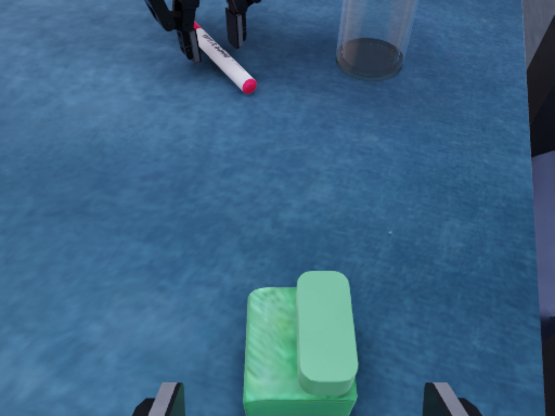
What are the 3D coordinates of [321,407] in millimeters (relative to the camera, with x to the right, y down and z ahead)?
(24, 108, 244)

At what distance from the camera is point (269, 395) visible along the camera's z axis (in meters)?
0.232

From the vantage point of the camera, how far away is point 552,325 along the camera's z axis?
0.560 m

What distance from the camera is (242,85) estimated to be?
17.16 inches

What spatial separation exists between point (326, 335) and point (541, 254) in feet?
1.617

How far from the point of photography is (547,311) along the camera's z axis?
21.63 inches

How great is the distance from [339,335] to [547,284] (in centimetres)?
46.0

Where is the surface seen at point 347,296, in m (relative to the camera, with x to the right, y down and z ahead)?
(0.038, 0.048, 0.243)

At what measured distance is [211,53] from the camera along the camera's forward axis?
0.468 m

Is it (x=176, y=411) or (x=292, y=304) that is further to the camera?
(x=292, y=304)

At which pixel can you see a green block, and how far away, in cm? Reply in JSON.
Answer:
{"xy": [320, 367], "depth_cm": 21.9}

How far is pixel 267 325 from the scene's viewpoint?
0.256 m

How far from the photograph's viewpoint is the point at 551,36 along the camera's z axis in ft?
2.329

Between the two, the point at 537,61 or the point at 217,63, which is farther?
the point at 537,61

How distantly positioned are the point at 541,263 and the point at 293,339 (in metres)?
0.479

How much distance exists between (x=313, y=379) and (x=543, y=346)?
0.429 meters

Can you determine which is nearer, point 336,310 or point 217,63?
point 336,310

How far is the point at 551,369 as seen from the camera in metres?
0.493
